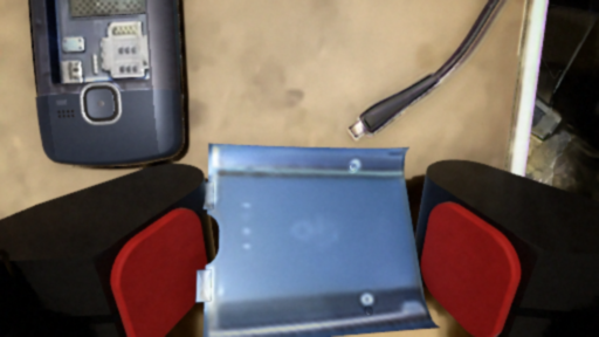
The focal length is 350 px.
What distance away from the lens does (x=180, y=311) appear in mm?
104

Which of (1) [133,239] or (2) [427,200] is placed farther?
(2) [427,200]

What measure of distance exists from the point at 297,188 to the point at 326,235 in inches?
0.72

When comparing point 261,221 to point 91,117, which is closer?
point 261,221

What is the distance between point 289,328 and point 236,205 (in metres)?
0.040

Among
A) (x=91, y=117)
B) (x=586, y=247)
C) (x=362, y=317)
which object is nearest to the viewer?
(x=586, y=247)

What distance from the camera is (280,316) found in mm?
103

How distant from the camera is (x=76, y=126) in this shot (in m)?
0.140

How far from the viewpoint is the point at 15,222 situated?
89mm

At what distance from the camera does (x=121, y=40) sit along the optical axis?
0.143 meters

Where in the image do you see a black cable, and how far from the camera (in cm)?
[370, 124], 14.6 cm

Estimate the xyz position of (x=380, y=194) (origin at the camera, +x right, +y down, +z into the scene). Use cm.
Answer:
(2.9, 0.9, 12.4)

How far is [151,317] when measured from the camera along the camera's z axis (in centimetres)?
9.3

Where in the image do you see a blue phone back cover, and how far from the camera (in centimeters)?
(321,273), 11.1 centimeters

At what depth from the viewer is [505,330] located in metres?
0.090

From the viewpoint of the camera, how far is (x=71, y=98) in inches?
5.47

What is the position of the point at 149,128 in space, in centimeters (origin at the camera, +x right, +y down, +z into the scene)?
(-6.0, -1.6, 14.0)

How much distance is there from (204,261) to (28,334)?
0.045 meters
